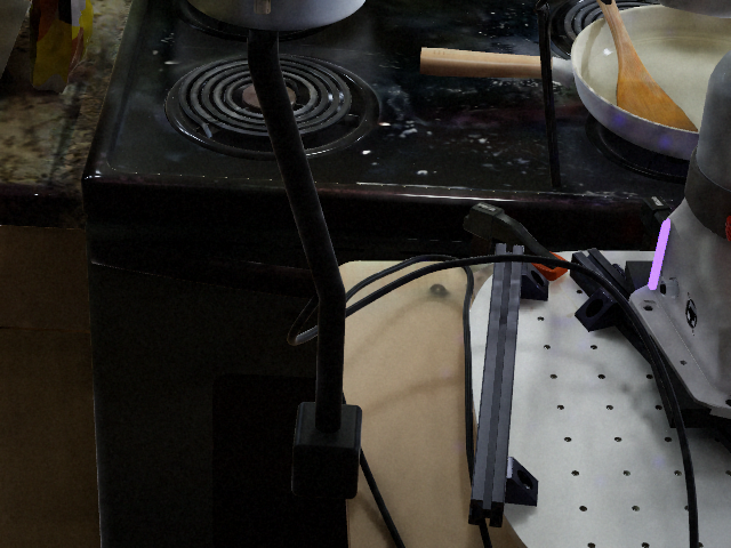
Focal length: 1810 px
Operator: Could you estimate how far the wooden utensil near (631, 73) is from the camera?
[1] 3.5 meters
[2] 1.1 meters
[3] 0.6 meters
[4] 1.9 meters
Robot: 4
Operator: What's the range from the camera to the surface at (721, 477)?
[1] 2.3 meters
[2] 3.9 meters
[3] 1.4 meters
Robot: 3
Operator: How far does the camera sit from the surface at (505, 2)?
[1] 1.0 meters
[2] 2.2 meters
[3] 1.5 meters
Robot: 2
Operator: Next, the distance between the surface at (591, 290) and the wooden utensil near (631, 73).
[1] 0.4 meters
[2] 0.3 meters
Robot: 1
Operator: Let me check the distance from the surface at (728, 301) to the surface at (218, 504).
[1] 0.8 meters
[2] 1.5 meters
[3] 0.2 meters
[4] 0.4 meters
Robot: 1
